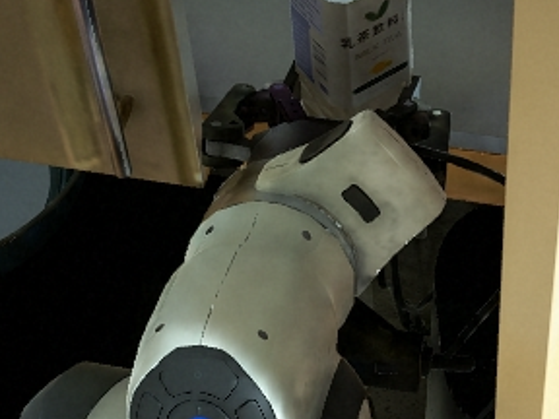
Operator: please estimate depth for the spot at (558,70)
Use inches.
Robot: 19 inches.
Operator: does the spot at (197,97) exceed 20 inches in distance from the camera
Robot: Yep.
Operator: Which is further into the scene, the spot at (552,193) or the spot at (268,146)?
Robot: The spot at (268,146).
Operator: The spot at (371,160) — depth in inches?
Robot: 34 inches.
